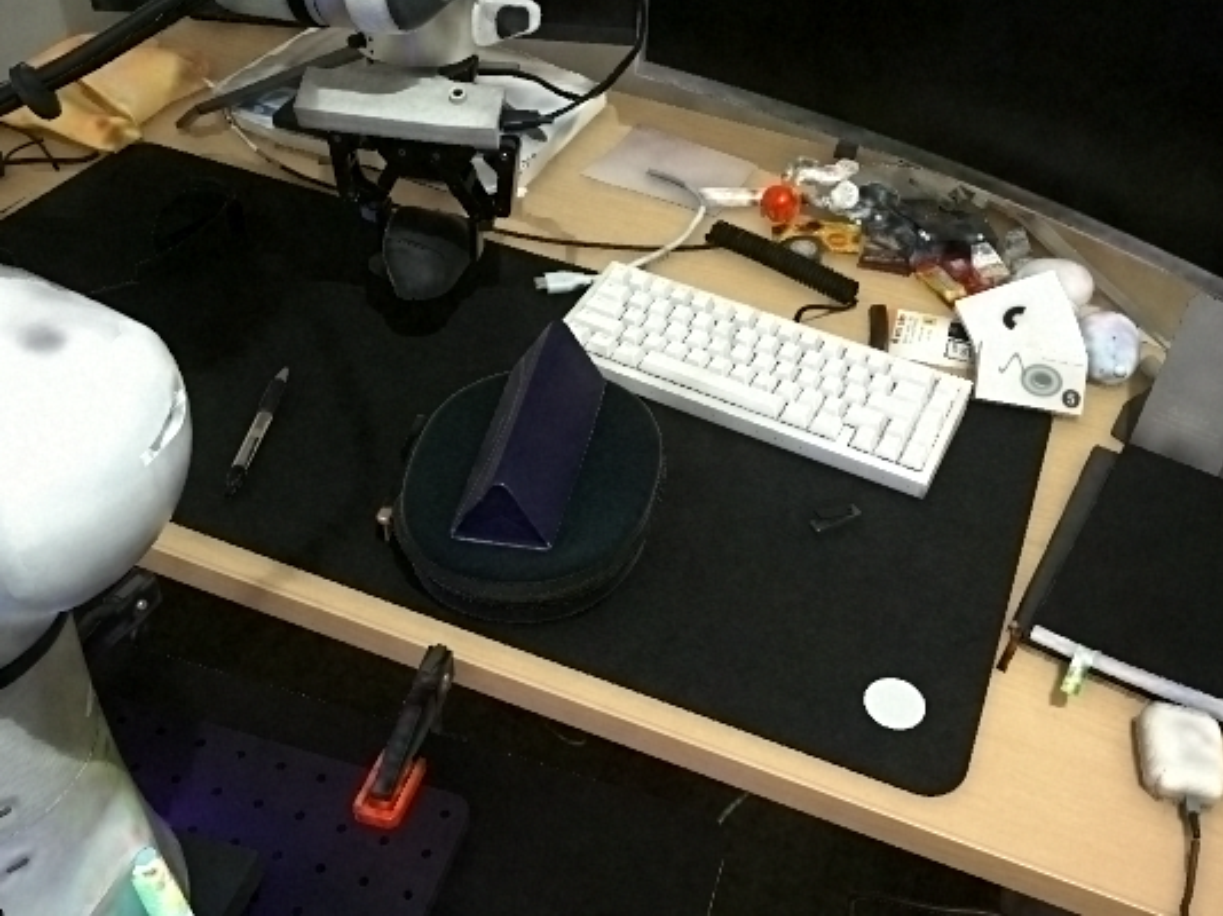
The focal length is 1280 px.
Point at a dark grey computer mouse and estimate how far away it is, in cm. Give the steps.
Location: (424, 269)
Edges: (378, 253), (469, 253)
Size in the image = 469 − 378 = 91 px
Real size ≈ 7.0 cm
Distance from the camera = focal length × real size ÷ size in the image = 1280 × 7.0 ÷ 91 = 98.5 cm
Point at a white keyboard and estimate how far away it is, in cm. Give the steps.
Location: (761, 385)
Edges: (575, 305), (950, 441)
Size in the image = √((950 − 575)² + (441 − 305)²) = 399 px
Real size ≈ 31.8 cm
Distance from the camera = focal length × real size ÷ size in the image = 1280 × 31.8 ÷ 399 = 102.0 cm
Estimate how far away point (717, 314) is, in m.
1.034
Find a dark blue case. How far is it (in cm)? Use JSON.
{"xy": [534, 456], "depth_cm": 78.3}
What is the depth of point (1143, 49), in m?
0.982
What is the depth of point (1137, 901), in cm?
70.6
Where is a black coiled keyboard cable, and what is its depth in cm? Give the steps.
Location: (731, 234)
Edges: (712, 228), (856, 295)
Size in the image = √((856 − 712)² + (295 − 228)²) = 159 px
Real size ≈ 14.9 cm
Distance from the camera = focal length × real size ÷ size in the image = 1280 × 14.9 ÷ 159 = 119.9 cm
